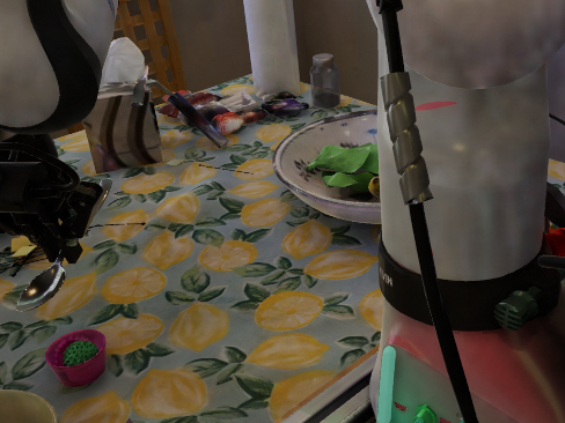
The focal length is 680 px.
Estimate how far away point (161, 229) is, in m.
0.965
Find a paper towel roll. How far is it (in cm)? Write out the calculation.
Pixel: (269, 28)
Opposite edges: (246, 28), (295, 23)
Size in the image = √((295 − 246)² + (28 − 23)²) = 49 px
True size ≈ 9.8 cm
Depth = focal length × true size / size in the image = 680 × 9.8 / 49 = 136.0 cm
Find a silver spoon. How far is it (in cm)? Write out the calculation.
Pixel: (39, 284)
Opposite edges: (20, 311), (62, 267)
Size in the image = √((62 − 20)² + (311 − 267)²) = 61 px
True size ≈ 6.4 cm
Depth = focal length × true size / size in the image = 680 × 6.4 / 61 = 71.3 cm
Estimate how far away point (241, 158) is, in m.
1.177
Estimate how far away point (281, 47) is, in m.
1.382
